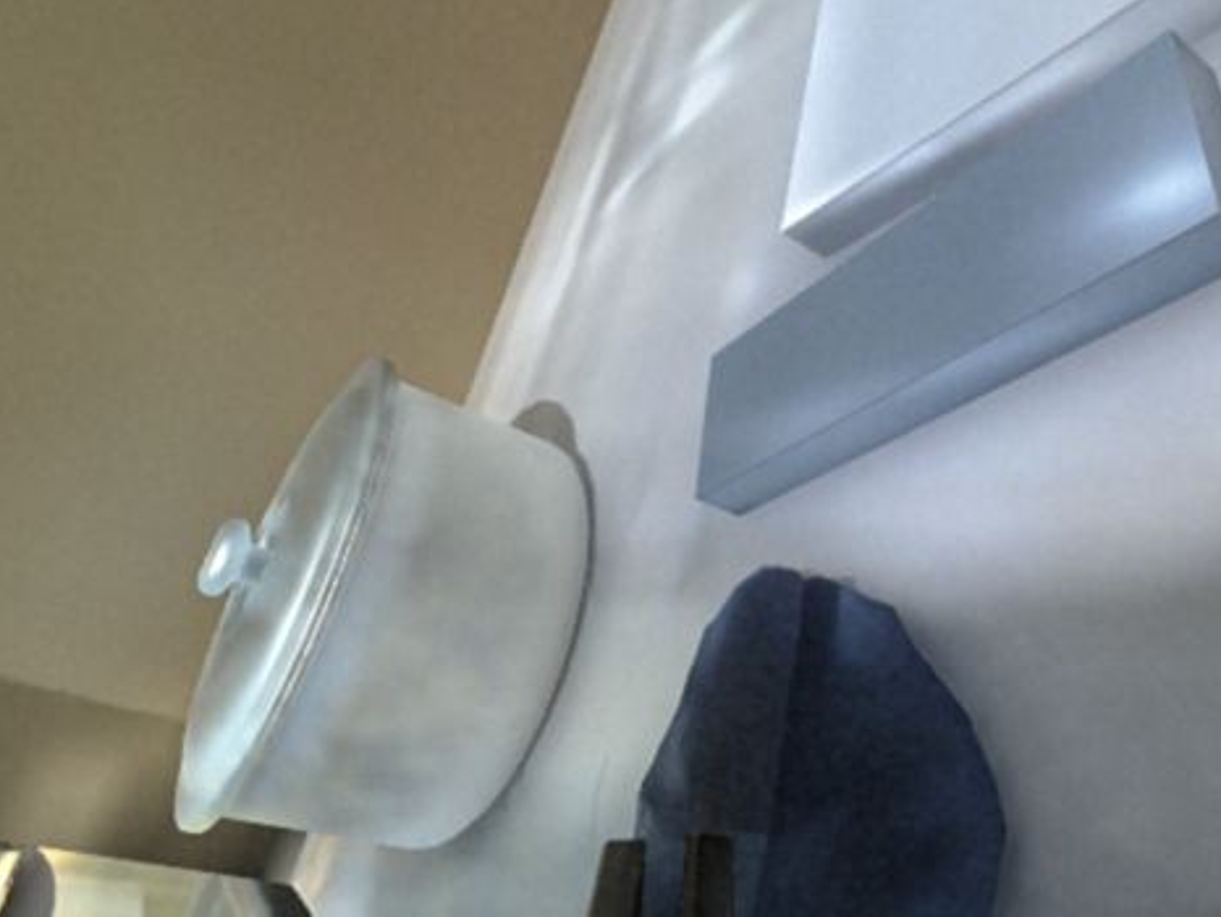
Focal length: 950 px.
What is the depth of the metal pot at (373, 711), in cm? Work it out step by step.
Real span ≈ 15.1 cm
Edge pixels: (342, 838), (513, 429)
Span in pixels = sqrt((513 - 342)^2 + (838 - 429)^2) = 443 px
Depth = focal length * real span / span in pixels = 950 * 15.1 / 443 = 32.4 cm
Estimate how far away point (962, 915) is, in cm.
16.2
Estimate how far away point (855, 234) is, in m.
0.282
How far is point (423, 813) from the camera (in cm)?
32.0
